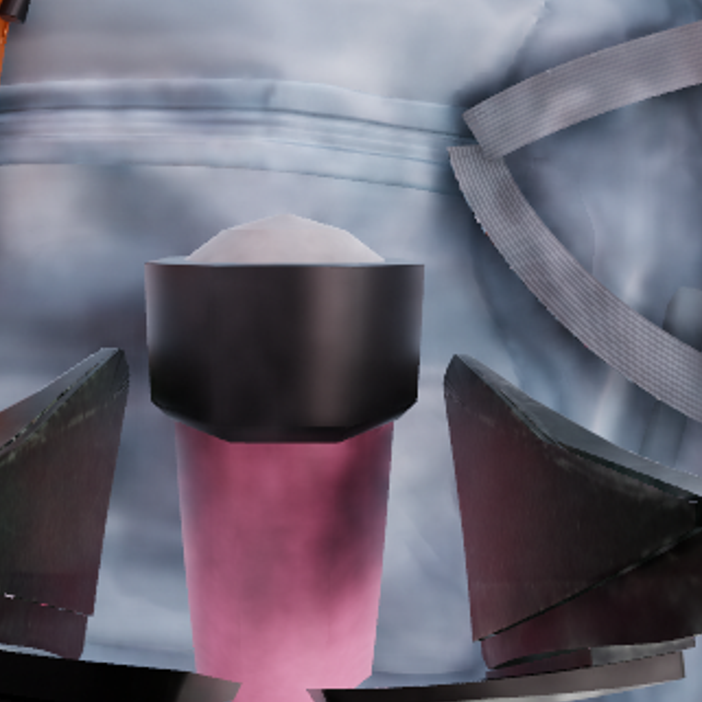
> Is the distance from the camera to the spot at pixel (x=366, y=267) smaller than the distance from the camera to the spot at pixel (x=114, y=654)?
yep
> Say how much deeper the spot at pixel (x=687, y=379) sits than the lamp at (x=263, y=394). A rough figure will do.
0.03m
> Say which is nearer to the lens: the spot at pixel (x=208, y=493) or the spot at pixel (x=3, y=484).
the spot at pixel (x=3, y=484)
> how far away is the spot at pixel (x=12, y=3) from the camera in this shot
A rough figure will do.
0.14m
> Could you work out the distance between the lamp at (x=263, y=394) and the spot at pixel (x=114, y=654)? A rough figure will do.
0.15m
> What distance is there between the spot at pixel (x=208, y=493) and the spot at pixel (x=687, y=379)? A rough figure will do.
0.13m
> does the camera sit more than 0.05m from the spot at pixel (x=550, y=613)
yep
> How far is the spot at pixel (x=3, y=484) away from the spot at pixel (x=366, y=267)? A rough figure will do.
0.08m
